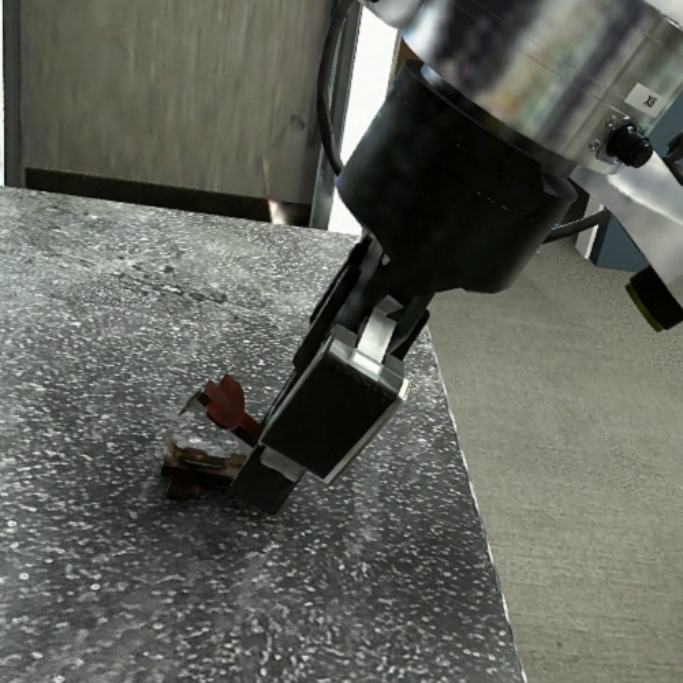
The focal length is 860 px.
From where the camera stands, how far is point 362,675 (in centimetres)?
29.5

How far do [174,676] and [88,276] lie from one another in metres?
0.322

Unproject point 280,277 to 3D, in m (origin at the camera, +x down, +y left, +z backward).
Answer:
(-0.044, 0.042, -0.593)

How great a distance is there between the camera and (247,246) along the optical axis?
63.7 centimetres

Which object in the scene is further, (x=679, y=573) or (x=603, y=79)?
(x=679, y=573)

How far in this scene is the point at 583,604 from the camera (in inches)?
64.79

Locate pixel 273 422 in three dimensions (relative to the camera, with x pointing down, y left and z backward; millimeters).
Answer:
(28, 23, -292)

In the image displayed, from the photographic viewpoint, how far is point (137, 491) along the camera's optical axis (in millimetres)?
362

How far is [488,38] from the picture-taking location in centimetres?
24.5

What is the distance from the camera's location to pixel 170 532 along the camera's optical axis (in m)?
0.343

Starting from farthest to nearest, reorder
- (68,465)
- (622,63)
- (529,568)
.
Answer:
(529,568)
(68,465)
(622,63)

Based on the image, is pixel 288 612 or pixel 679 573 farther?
pixel 679 573

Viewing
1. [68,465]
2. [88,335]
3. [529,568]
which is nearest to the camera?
[68,465]

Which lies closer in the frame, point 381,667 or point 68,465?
point 381,667

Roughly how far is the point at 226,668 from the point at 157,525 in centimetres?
7.6

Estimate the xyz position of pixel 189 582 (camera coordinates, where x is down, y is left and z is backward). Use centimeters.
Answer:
(8.9, 5.7, -32.0)

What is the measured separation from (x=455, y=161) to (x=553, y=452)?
1.945 meters

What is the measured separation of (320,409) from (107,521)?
119mm

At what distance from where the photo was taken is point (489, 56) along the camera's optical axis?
0.246m

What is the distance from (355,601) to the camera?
12.81 inches

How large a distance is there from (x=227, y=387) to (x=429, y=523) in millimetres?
106

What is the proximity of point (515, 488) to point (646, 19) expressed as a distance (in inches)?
70.75

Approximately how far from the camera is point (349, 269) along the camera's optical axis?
30.7 cm
